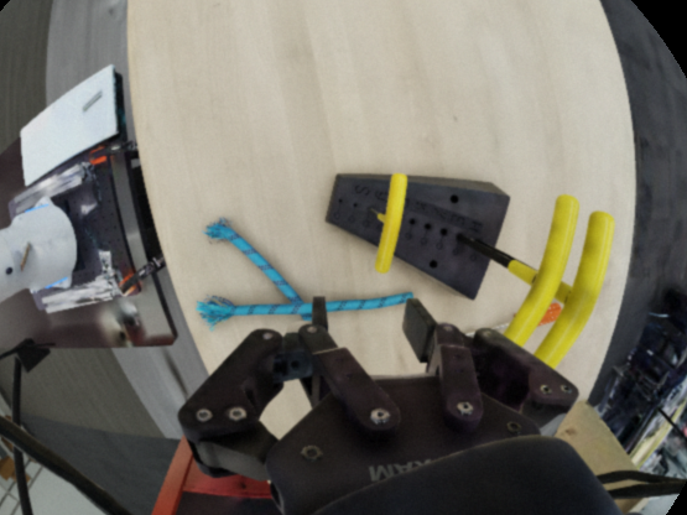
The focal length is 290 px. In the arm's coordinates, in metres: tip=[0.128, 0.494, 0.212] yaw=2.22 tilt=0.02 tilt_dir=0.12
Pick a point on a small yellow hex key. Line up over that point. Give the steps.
Small yellow hex key: at (396, 204)
Going straight down, the gripper lands at: (342, 242)
Offset right in the image ≈ 0.028 m
Offset up in the image ≈ 0.059 m
Image right, in the arm's axes = (cos(yaw), sin(yaw)) = (cos(2.22), sin(2.22)) = (-0.605, 0.797)
Image up, in the arm's axes = (-sin(yaw), cos(yaw)) = (-0.797, -0.605)
Move = offset right · image right + offset up · image up = 0.028 · (-0.605, 0.797) + 0.059 · (-0.797, -0.605) = (-0.064, -0.013) m
Goal = tip + move = (0.128, 0.494) + (-0.064, -0.013) = (0.064, 0.481) m
Distance to move = √((-0.064)² + (-0.013)²) = 0.065 m
Already lined up (within 0.02 m)? 0.065 ≥ 0.02, so no
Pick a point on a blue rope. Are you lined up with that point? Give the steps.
Blue rope: at (223, 311)
Going straight down, the gripper lands at: (342, 242)
Offset right in the image ≈ -0.143 m
Offset up in the image ≈ -0.087 m
Image right, in the arm's axes = (cos(yaw), sin(yaw)) = (cos(2.22), sin(2.22)) = (-0.605, 0.797)
Image up, in the arm's axes = (-sin(yaw), cos(yaw)) = (-0.797, -0.605)
Move = offset right · image right + offset up · image up = -0.143 · (-0.605, 0.797) + (-0.087) · (-0.797, -0.605) = (0.156, -0.061) m
Goal = tip + move = (0.128, 0.494) + (0.156, -0.061) = (0.284, 0.433) m
Distance to move = √(0.156² + (-0.061)²) = 0.168 m
Lined up (within 0.02 m)? 0.168 ≥ 0.02, so no
